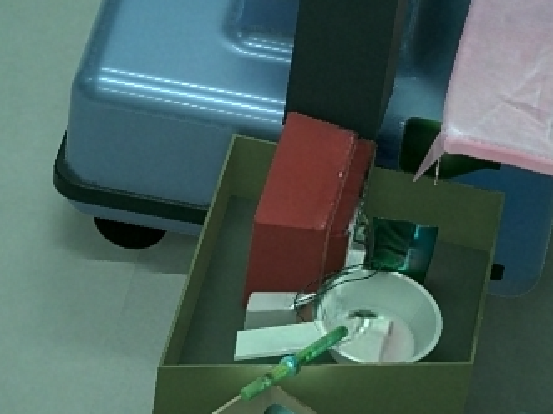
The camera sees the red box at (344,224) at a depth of 4.30 metres.
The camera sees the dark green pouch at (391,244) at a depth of 4.34 metres.
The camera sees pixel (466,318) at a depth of 4.42 metres.
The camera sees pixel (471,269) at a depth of 4.50 metres.
